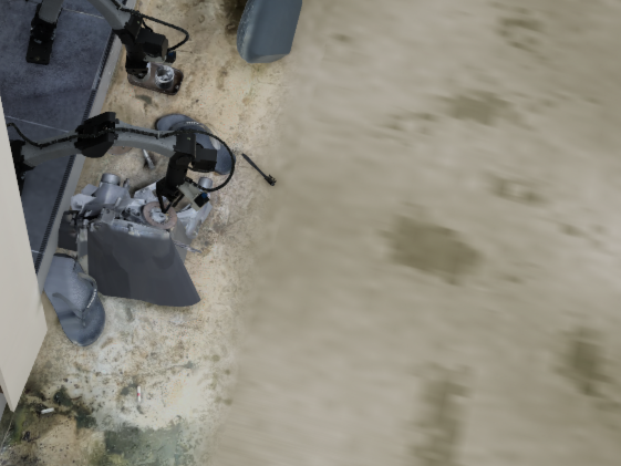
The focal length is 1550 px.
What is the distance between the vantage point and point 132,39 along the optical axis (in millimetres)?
4427

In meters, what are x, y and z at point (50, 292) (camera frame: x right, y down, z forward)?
(-0.756, 0.174, 4.500)

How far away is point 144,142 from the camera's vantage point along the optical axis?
4.203 meters

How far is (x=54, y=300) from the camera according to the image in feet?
14.738

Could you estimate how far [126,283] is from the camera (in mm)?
4445

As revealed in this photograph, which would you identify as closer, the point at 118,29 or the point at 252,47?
the point at 118,29

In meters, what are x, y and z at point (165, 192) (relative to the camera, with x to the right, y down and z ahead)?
(-0.408, -0.115, 4.355)

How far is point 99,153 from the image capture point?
4219 millimetres

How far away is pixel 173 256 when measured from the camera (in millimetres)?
4372

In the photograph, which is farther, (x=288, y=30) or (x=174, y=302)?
(x=288, y=30)

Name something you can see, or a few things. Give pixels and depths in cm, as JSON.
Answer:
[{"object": "grey metal mechanical assembly", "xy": [125, 239], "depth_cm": 431.9}, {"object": "grey flip flop", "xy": [70, 299], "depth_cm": 449.8}]

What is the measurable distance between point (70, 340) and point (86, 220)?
34.7 centimetres

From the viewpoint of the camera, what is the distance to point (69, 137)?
4.225 meters

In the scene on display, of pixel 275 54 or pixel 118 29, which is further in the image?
pixel 275 54

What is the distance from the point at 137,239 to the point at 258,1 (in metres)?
0.908

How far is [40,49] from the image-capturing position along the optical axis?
4.604 metres

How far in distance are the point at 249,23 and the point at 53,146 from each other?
2.655 feet

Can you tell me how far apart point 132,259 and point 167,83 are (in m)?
0.663
